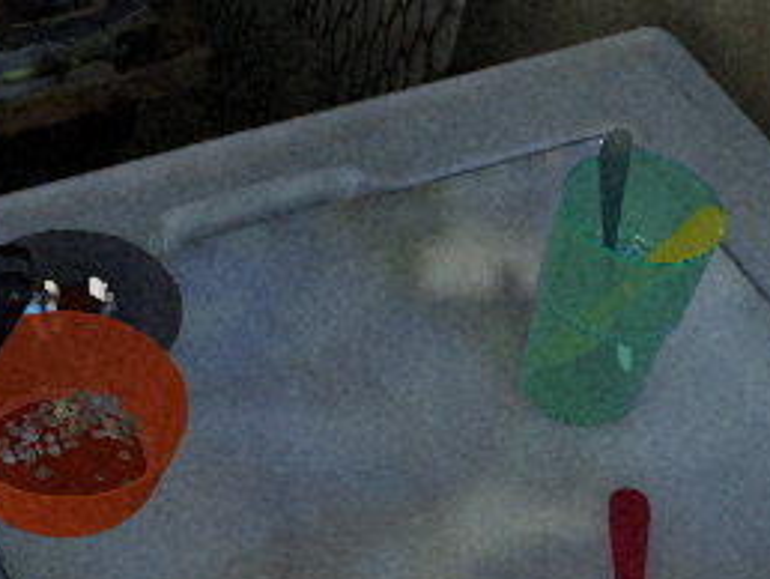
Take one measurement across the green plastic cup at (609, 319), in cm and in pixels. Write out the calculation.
Actual size: about 15.5 cm
Edge pixels: (579, 426), (656, 155)
Apparent size = sqrt((656 - 579)^2 + (426 - 155)^2) = 282 px
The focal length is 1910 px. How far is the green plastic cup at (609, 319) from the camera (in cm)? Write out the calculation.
Depth = focal length * actual size / apparent size = 1910 * 15.5 / 282 = 105.0 cm
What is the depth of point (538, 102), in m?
1.268
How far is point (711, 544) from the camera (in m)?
1.044
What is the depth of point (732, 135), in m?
1.263
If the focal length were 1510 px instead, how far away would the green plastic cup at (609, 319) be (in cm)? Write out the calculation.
Depth = focal length * actual size / apparent size = 1510 * 15.5 / 282 = 83.0 cm
